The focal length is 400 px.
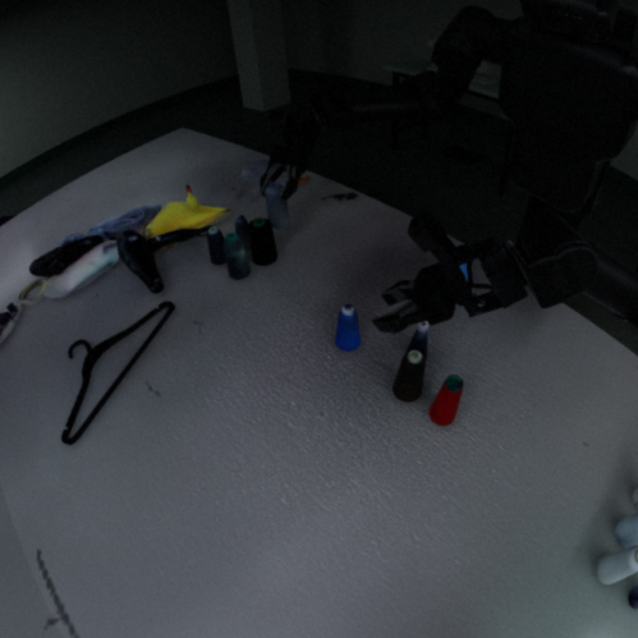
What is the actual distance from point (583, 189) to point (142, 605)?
1.051 m

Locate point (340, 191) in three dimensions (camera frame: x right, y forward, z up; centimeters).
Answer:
(7.0, 122.7, 40.1)

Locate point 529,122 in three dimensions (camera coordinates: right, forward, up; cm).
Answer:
(39.0, 62.3, 37.1)

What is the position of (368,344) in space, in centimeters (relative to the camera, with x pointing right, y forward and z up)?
(9.9, 79.5, -5.0)

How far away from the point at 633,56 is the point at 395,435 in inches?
30.09

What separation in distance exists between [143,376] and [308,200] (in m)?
0.720

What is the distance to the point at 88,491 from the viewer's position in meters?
0.588

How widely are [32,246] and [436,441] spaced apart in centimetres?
142.2

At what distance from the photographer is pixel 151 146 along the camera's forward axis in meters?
1.694

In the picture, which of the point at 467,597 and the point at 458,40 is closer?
the point at 467,597

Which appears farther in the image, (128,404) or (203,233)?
(203,233)

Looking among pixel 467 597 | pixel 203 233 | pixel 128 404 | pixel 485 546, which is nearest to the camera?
pixel 467 597

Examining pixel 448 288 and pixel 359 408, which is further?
pixel 359 408

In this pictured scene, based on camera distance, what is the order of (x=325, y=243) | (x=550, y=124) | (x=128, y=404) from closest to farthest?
(x=550, y=124), (x=128, y=404), (x=325, y=243)

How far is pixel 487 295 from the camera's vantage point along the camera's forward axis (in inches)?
23.26

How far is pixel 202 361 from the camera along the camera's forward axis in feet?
2.572

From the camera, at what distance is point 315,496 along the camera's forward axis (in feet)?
1.923

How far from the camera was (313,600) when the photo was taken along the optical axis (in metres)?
0.473

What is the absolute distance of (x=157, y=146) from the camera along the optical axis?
1.680 metres

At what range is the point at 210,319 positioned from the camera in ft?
2.838

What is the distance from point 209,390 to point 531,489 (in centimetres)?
60.5

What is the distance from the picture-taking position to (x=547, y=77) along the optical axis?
53.5cm

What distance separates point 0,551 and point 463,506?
83.0 cm
